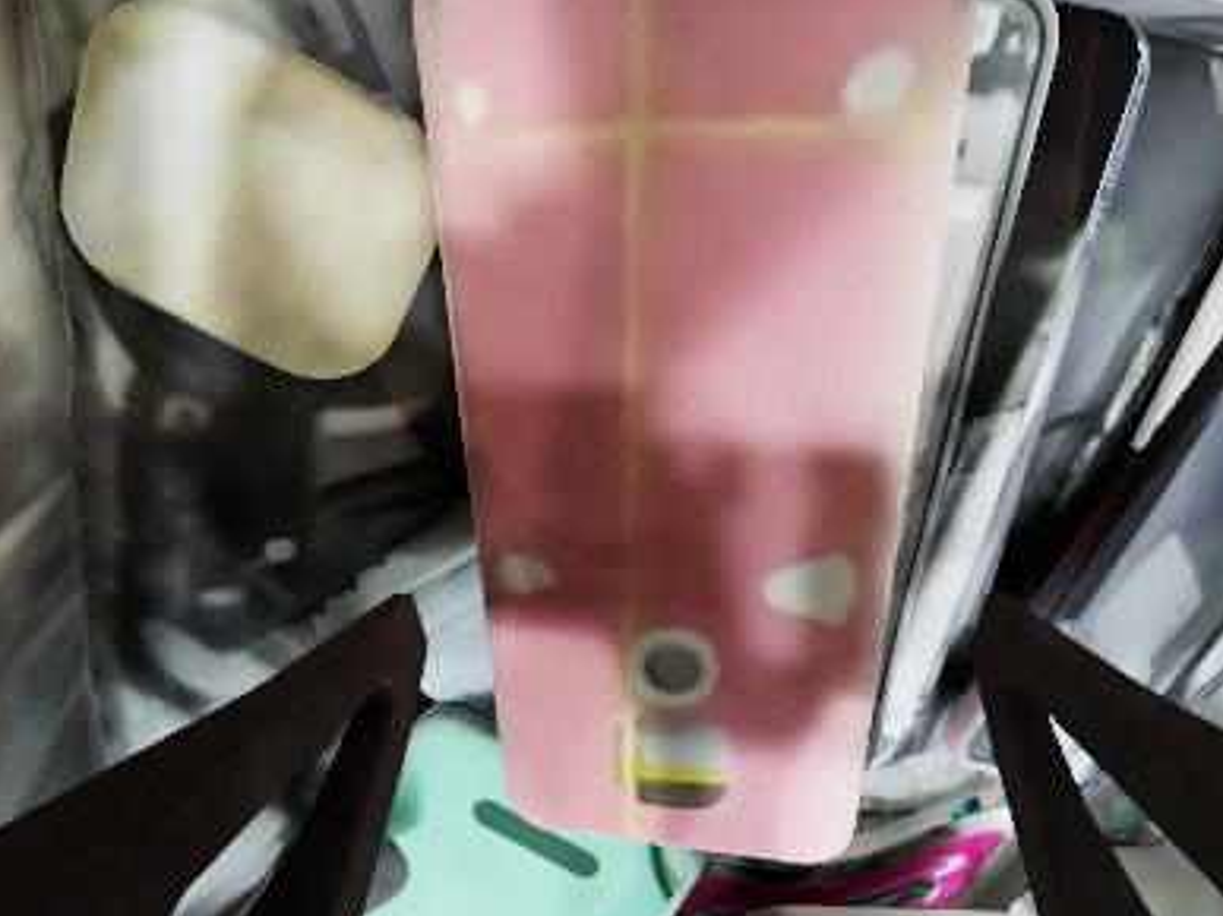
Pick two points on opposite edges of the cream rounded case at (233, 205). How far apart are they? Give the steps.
Actual span ≈ 4.6 cm
Edges: (177, 318), (307, 57)
Span in pixels = √((307 − 177)² + (318 − 57)²) = 292 px
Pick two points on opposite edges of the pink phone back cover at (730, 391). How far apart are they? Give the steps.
Actual span ≈ 7.7 cm
Edges: (459, 391), (919, 391)
Span in pixels = 919 − 459 = 460 px
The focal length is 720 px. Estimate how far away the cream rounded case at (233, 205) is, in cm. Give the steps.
Distance = focal length × actual span ÷ span in pixels = 720 × 4.6 ÷ 292 = 11.3 cm
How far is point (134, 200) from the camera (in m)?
0.11
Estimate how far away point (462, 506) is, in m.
0.16
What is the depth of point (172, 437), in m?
0.13
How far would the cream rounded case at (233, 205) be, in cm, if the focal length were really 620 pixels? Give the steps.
Distance = focal length × actual span ÷ span in pixels = 620 × 4.6 ÷ 292 = 9.8 cm
